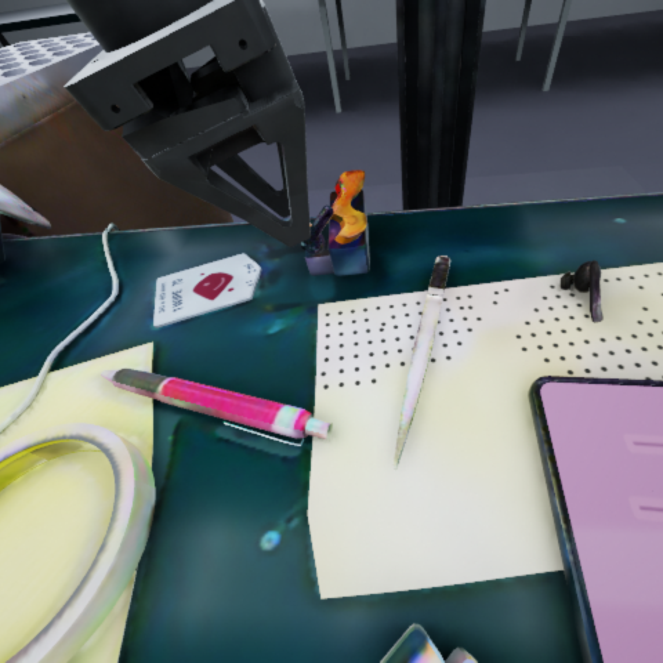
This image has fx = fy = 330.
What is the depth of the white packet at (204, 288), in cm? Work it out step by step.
Actual size ≈ 7.3 cm
Edges: (154, 304), (260, 271)
Size in pixels = √((260 − 154)² + (304 − 271)²) = 111 px
Depth = focal length × actual size ÷ size in pixels = 330 × 7.3 ÷ 111 = 21.7 cm
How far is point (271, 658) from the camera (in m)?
0.109
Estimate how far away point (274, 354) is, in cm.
18.9
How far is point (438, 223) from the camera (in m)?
0.254
